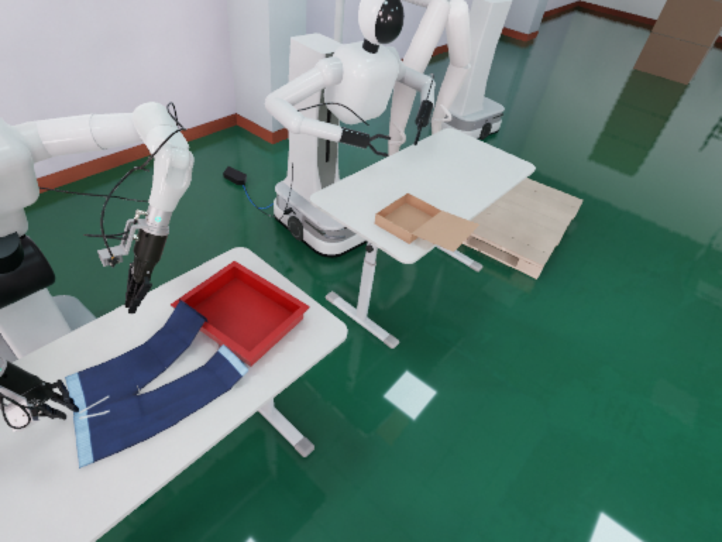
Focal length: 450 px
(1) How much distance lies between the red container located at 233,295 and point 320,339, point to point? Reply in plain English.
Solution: The actual distance between the red container located at 233,295 and point 320,339 is close to 35 centimeters.
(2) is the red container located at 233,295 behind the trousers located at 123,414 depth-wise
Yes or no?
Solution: Yes
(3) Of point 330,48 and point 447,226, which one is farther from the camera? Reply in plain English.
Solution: Comparing how far point 447,226 and point 330,48 are from the camera, the farther is point 330,48.
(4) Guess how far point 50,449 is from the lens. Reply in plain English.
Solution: The range from the camera to point 50,449 is 113 centimeters.
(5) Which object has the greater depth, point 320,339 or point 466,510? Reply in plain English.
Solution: In terms of distance to the camera, between point 320,339 and point 466,510 the larger belongs to point 466,510.
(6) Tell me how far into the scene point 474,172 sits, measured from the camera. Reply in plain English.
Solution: Point 474,172 sits 237 centimeters from the camera.
